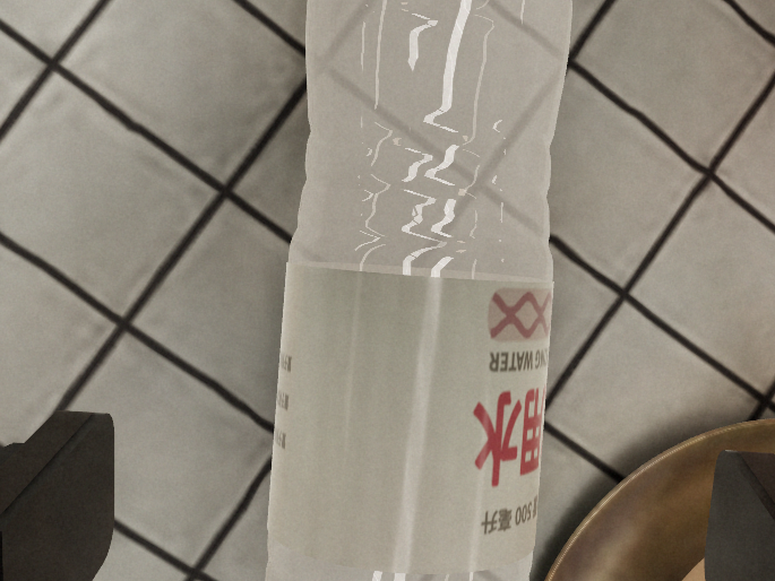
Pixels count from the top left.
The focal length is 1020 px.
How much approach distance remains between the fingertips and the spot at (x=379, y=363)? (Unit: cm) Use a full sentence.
The axial distance from the jaws to the spot at (x=379, y=363) is 3.7 cm.
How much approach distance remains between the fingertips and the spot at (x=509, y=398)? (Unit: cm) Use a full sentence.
The axial distance from the jaws to the spot at (x=509, y=398) is 4.2 cm.
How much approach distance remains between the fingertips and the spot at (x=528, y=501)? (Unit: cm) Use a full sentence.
The axial distance from the jaws to the spot at (x=528, y=501) is 4.6 cm.
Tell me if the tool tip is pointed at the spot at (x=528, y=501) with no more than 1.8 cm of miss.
no
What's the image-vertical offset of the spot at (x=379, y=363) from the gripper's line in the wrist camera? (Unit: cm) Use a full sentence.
The up/down offset of the spot at (x=379, y=363) from the tool axis, in the tool frame, is 0.5 cm up.
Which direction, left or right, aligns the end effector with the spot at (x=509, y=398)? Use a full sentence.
Horizontally, the spot at (x=509, y=398) is offset from the gripper to the right.
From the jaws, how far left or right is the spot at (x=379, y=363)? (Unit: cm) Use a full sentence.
Centering the tool tip on the spot at (x=379, y=363) calls for a sideways translation of 0.7 cm left.
